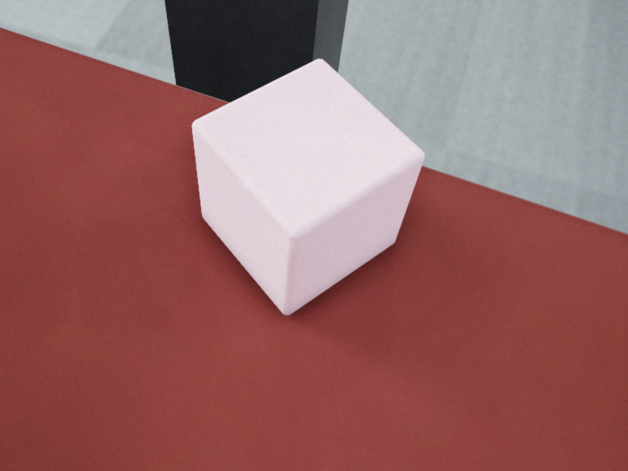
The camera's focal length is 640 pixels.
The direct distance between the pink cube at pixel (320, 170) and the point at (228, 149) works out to 0.027 meters.
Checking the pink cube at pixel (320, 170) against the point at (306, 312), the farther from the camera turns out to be the point at (306, 312).
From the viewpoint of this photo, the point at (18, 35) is 0.270 meters away.
